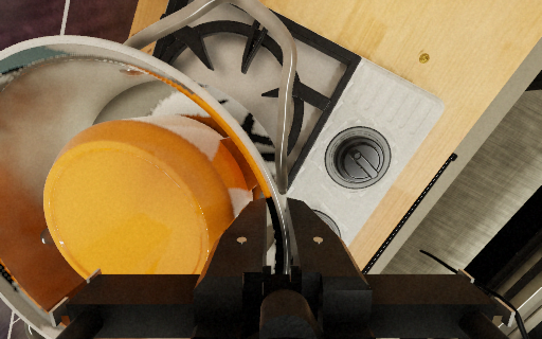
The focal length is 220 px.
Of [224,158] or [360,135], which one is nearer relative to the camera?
[224,158]

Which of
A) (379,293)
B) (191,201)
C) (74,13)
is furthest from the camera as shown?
(74,13)

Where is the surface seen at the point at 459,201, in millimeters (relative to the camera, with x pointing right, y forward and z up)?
(764, 891, -131)

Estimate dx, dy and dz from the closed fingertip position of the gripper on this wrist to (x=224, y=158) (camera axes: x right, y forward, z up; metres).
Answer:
(-0.024, 0.003, 0.029)

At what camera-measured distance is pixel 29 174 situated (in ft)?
0.362

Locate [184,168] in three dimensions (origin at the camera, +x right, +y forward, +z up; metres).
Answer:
(-0.032, 0.083, 0.000)

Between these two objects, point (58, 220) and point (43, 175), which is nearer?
point (58, 220)

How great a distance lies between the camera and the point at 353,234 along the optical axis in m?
0.192

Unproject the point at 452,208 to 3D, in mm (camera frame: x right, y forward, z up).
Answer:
(742, 901, -158)

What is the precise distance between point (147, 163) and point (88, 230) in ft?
0.148

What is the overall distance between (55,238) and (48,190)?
0.024 meters

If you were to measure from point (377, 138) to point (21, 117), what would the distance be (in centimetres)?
20.2

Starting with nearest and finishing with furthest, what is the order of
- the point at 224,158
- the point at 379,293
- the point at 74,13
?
the point at 379,293 < the point at 224,158 < the point at 74,13

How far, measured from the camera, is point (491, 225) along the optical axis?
0.898 metres

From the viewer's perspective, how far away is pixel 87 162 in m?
0.086

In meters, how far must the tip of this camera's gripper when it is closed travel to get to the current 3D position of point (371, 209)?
0.118

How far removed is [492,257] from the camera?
231 millimetres

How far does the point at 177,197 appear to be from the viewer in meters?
0.084

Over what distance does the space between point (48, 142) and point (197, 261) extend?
10.0 cm

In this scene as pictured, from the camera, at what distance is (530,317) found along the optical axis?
0.202 meters

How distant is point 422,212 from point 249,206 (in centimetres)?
28.3

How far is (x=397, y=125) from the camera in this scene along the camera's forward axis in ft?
0.547

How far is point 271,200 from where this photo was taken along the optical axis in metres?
0.070

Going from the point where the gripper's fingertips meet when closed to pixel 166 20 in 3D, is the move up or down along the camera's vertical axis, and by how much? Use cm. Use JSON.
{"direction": "up", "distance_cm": 7.0}

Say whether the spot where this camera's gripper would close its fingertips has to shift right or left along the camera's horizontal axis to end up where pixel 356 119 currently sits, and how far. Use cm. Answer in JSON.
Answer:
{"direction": "right", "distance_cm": 6.3}

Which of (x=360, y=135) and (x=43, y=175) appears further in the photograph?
(x=360, y=135)

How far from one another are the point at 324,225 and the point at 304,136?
11.7cm
